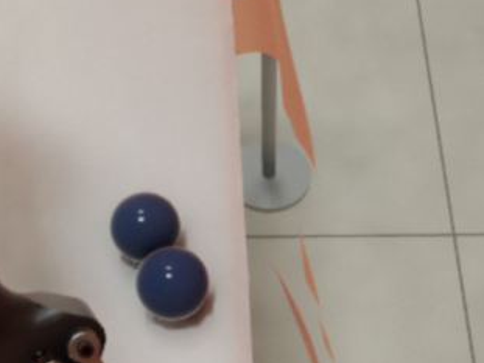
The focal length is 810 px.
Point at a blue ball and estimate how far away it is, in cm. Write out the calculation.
Pixel: (157, 282)
Endpoints: (171, 246), (171, 320)
Apparent size = 320 - 246 = 74 px
Real size ≈ 3.4 cm
Distance from the camera = focal length · real size / apparent size = 810 · 3.4 / 74 = 37.2 cm
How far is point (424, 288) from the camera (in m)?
1.227
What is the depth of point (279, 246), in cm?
127.1
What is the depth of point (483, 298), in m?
1.216
